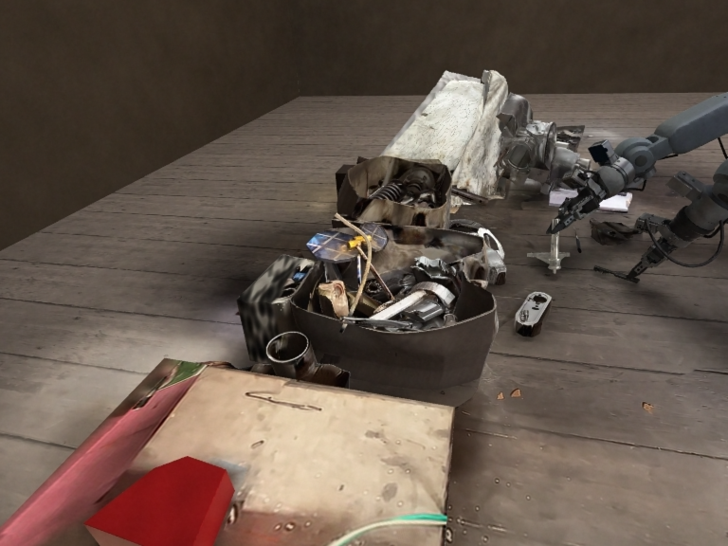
What's the distance to the grey oval cover seen at column 525, row 324 from the camera position? Give it in mm. Write numbers in words.
Answer:
Eight hundred ninety-one millimetres.
please estimate depth for the spot at pixel column 231, row 536
Give it in mm. Write numbers in words.
Answer:
Four hundred forty-eight millimetres.
At what distance from the camera does the silver engine case seen at column 521, row 151 appear? Give it in mm. Write numbers in words.
Answer:
One thousand three hundred fifty-four millimetres.
Is the crumpled dark brown sheet seen at column 620, row 229 more distant from the camera than 3000 millimetres? Return a boolean.
Answer:
False
For this image, determine the depth of the spot at pixel column 318, row 434. Give it in mm. Write numbers in words.
Answer:
Five hundred sixty-one millimetres.
